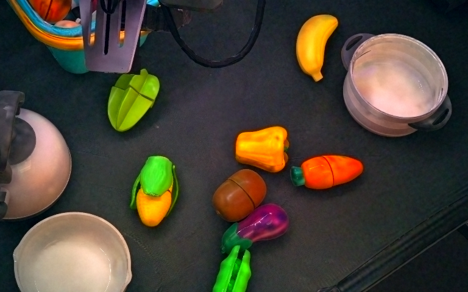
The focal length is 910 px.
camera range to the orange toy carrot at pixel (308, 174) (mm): 1011
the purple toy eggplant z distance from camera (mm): 972
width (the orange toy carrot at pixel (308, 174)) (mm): 45
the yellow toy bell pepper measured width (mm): 37
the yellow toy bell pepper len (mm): 55
